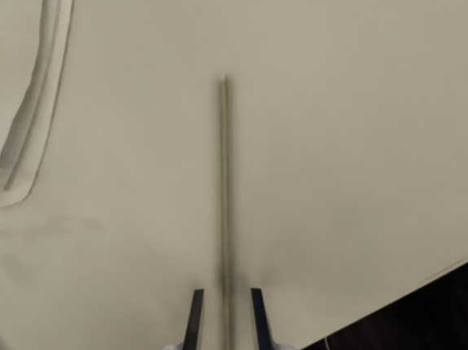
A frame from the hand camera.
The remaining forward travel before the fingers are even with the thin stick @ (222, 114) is 1.0 cm.
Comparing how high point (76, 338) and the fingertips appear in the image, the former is lower.
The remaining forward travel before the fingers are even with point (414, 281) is 1.4 cm.
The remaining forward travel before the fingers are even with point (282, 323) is 1.4 cm.
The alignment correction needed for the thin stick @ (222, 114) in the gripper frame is 0.3 cm to the left and 11.4 cm up.
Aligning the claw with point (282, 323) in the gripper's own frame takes 3.9 cm to the right and 3.2 cm down.
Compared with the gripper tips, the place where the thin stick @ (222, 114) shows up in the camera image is higher.
